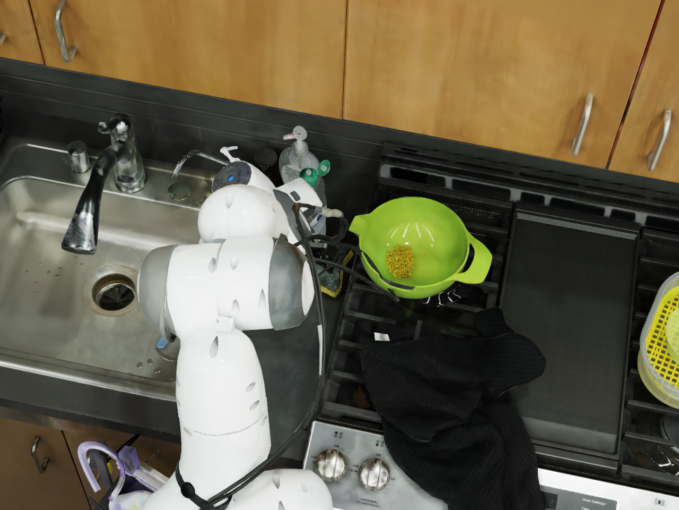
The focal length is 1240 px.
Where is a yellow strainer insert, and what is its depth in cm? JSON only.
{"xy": [675, 289], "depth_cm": 211.7}
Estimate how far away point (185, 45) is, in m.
1.764
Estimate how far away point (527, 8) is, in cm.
156.5
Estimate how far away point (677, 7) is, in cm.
151.0
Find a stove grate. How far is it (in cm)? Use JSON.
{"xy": [347, 345], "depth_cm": 207.4}
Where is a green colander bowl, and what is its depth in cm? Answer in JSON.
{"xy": [443, 234], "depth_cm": 216.3}
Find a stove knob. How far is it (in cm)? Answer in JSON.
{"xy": [376, 476], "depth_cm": 195.5}
